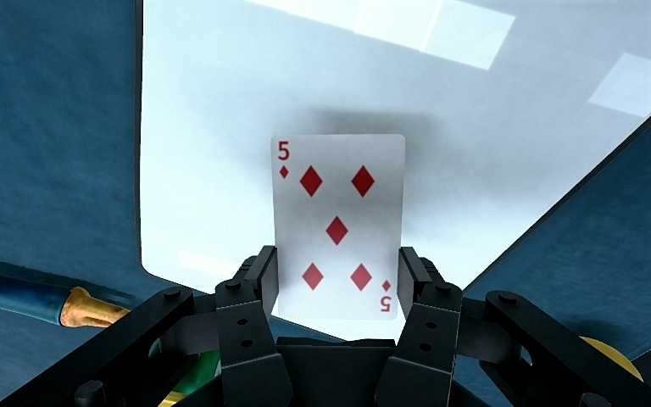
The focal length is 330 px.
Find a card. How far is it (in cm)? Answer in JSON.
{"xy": [333, 204], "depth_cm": 14.4}
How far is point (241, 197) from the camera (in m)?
0.202
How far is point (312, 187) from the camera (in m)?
0.143
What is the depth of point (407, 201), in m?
0.186
